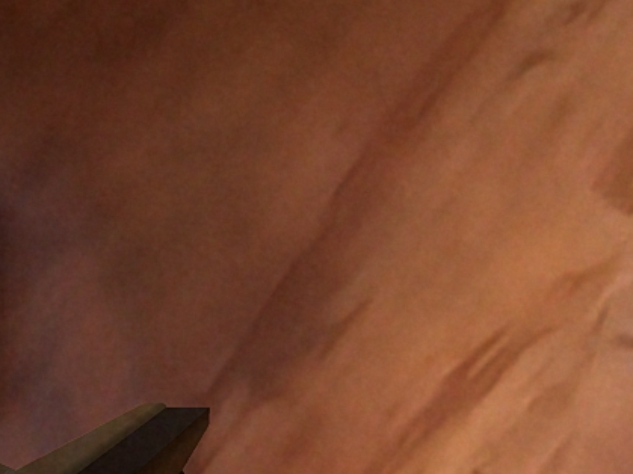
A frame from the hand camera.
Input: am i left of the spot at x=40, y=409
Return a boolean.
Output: False
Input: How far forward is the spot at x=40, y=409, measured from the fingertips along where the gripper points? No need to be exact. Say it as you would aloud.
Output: Twenty-nine centimetres.
